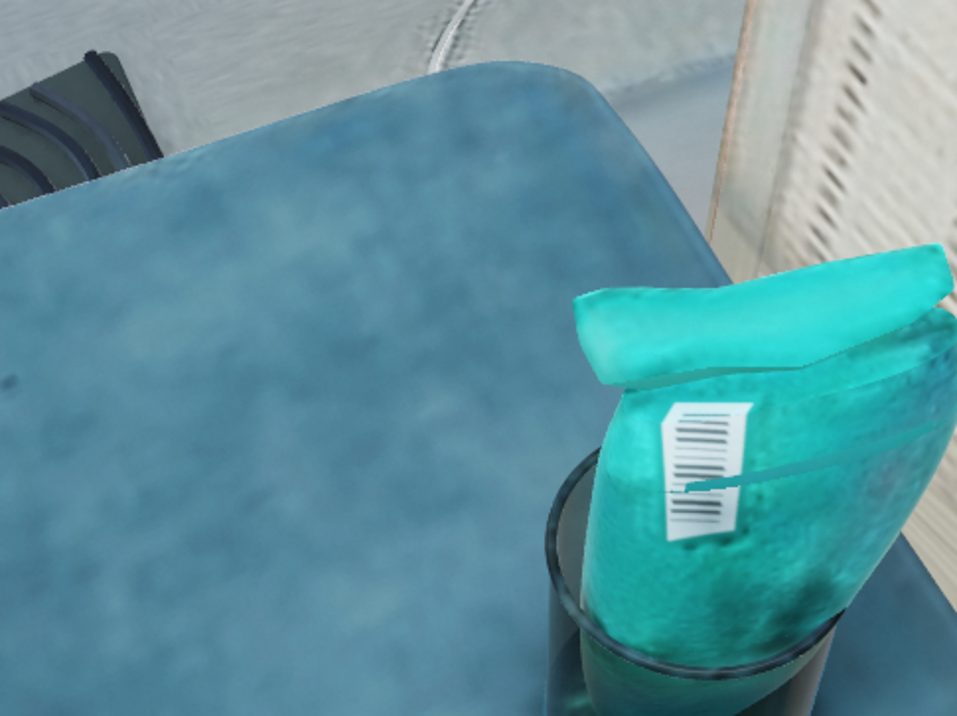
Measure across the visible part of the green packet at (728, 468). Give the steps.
Physical size: about 9.5 cm
Opposite edges: (594, 487), (950, 438)
Size in the image = sqrt((950 - 594)^2 + (487 - 438)^2) = 359 px
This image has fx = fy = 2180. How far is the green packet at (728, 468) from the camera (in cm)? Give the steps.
Distance from the camera = focal length * physical size / size in the image = 2180 * 9.5 / 359 = 57.7 cm
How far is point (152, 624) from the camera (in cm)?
69.3
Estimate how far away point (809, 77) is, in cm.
80.0
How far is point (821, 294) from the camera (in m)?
0.546
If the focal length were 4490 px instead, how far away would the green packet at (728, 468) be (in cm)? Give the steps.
Distance from the camera = focal length * physical size / size in the image = 4490 * 9.5 / 359 = 118.8 cm
